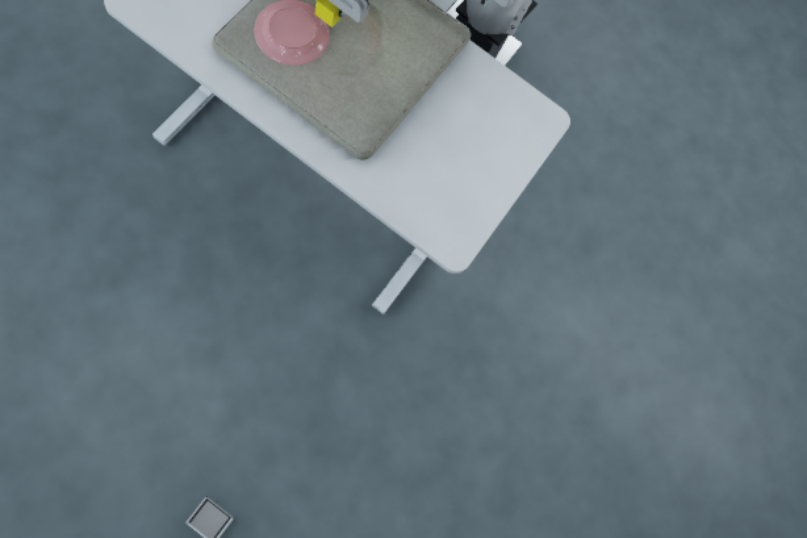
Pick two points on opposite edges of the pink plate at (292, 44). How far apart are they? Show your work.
Physical size ≈ 20.0 cm
Edge pixels: (253, 32), (329, 32)
Size in the image = 329 − 253 = 76 px
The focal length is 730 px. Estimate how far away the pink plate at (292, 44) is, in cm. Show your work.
Depth = focal length × physical size / size in the image = 730 × 20.0 / 76 = 192.1 cm
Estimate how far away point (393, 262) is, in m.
2.600
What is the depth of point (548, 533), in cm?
240.9
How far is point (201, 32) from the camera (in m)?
1.947
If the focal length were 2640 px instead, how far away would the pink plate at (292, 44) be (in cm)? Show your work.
Depth = focal length × physical size / size in the image = 2640 × 20.0 / 76 = 694.7 cm
